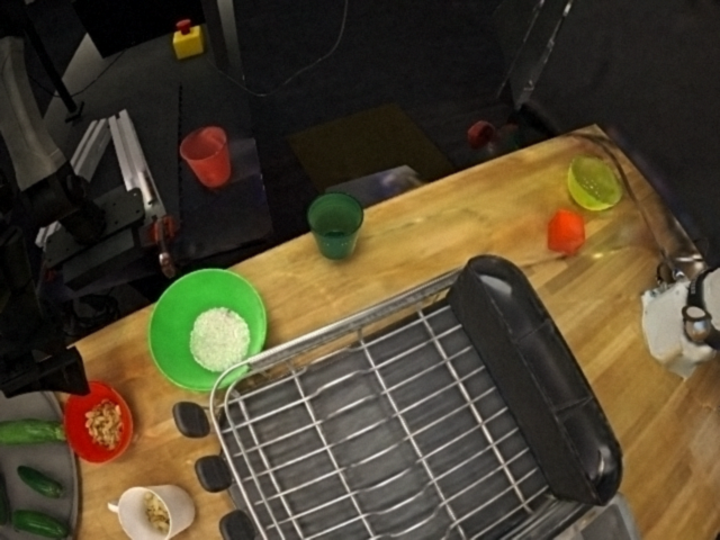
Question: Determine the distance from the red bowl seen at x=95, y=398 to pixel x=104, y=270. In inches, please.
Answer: Around 7.7 inches, point to point.

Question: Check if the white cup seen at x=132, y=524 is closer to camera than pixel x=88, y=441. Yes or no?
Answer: yes

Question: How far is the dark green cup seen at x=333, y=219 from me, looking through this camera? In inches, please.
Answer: 21.3 inches.

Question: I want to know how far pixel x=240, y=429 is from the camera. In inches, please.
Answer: 16.0 inches or so.

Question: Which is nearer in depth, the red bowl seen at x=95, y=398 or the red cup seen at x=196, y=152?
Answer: That would be the red bowl.

